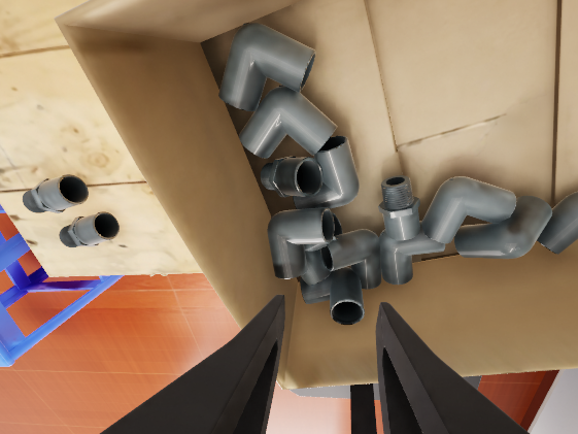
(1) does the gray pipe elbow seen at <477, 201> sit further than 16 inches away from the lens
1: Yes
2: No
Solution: 2: No
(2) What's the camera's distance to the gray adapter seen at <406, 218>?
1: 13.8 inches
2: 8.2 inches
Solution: 2: 8.2 inches
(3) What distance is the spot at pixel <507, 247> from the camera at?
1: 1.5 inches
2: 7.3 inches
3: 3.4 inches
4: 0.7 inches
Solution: 2: 7.3 inches
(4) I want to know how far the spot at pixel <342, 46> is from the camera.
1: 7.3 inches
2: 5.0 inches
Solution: 1: 7.3 inches
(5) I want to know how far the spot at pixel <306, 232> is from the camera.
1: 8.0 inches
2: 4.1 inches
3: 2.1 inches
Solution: 1: 8.0 inches
